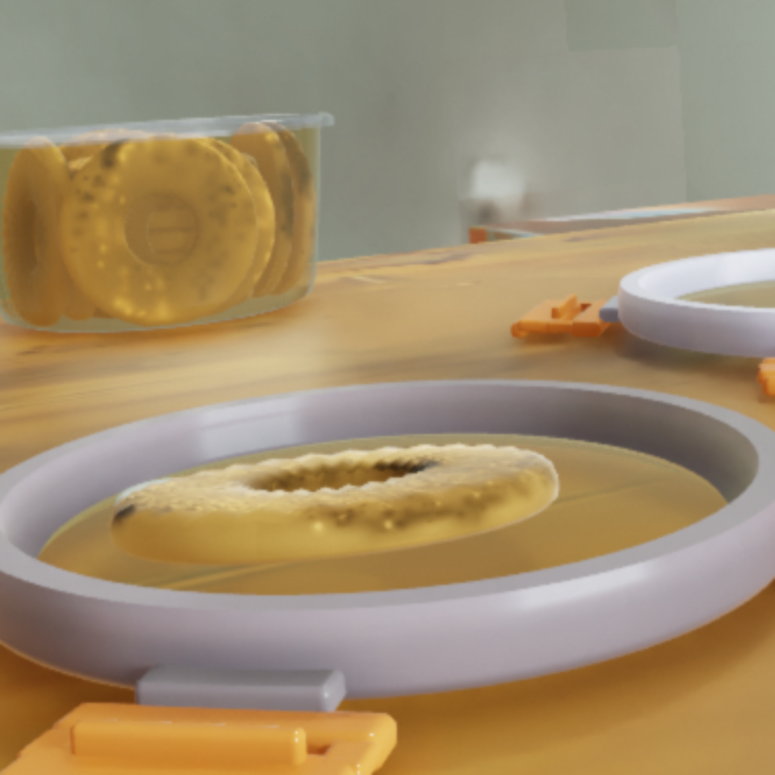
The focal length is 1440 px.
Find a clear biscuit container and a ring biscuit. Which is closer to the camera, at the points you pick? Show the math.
Clear biscuit container: at (104, 222), depth ≈ 40.2 cm
Ring biscuit: at (375, 517), depth ≈ 17.4 cm
Depths: 17.4 < 40.2
Closer to the camera: ring biscuit
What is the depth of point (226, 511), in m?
0.178
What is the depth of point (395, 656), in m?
0.154
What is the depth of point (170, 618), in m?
0.157
